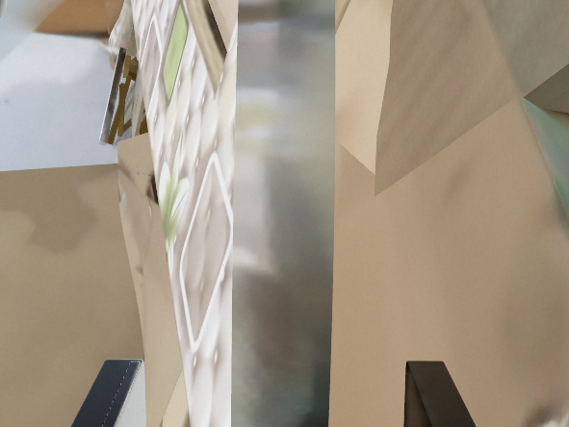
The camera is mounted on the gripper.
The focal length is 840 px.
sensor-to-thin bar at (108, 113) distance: 1.793 meters.
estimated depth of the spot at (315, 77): 0.153 meters.
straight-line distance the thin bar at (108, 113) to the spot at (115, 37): 0.283 meters.
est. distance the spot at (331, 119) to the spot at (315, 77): 0.008 meters.
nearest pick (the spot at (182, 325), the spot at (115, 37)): The spot at (182, 325).
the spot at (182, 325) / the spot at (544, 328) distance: 0.307 meters.
